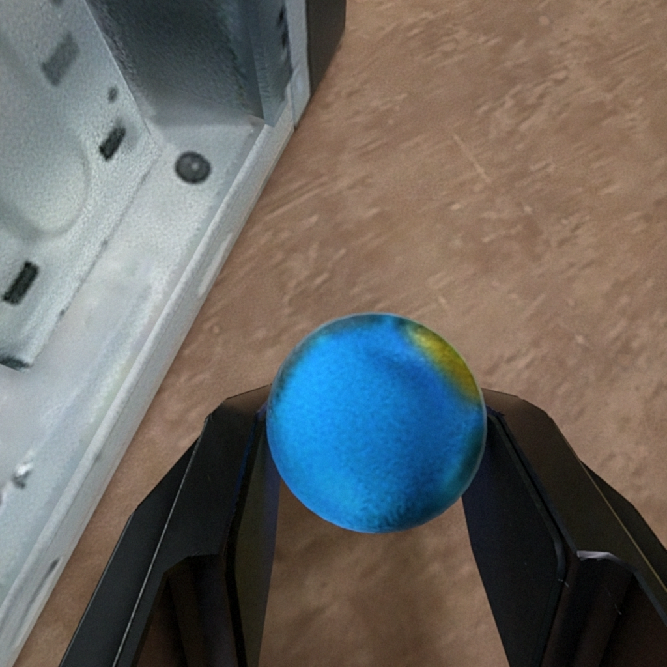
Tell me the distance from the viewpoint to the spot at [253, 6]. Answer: around 11.1 cm
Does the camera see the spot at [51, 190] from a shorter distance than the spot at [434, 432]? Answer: no
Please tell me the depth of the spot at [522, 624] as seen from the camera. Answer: around 6.3 cm
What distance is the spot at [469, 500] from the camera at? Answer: around 8.6 cm
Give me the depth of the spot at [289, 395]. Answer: around 7.5 cm
